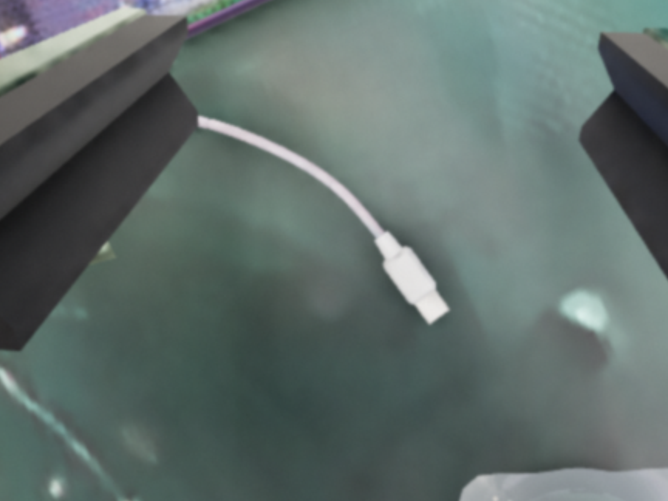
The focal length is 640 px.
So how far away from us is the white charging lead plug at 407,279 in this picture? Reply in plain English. The white charging lead plug at 407,279 lies at roughly 176 millimetres from the camera.
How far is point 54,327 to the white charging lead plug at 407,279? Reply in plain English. Point 54,327 and the white charging lead plug at 407,279 are 99 millimetres apart.
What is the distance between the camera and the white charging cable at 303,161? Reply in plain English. The white charging cable at 303,161 sits 178 millimetres from the camera.
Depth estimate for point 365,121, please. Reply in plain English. Point 365,121 lies at roughly 181 millimetres from the camera.
